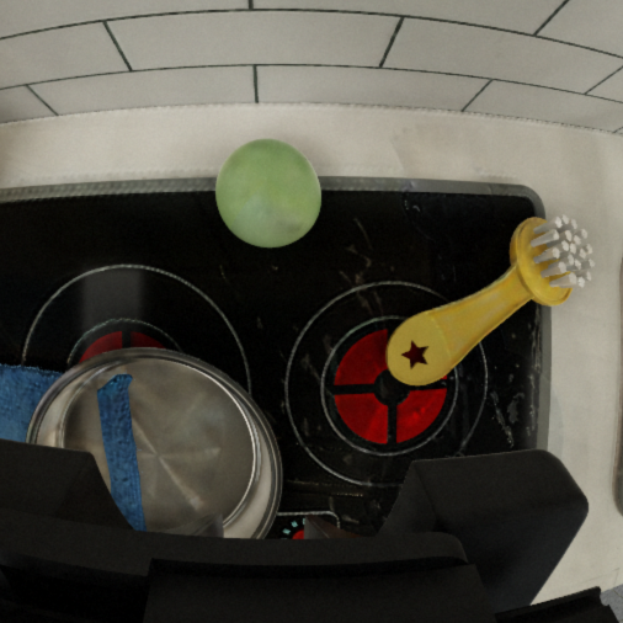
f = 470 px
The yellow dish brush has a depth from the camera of 19 centimeters.
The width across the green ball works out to 4 centimeters.
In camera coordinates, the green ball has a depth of 16 centimeters.
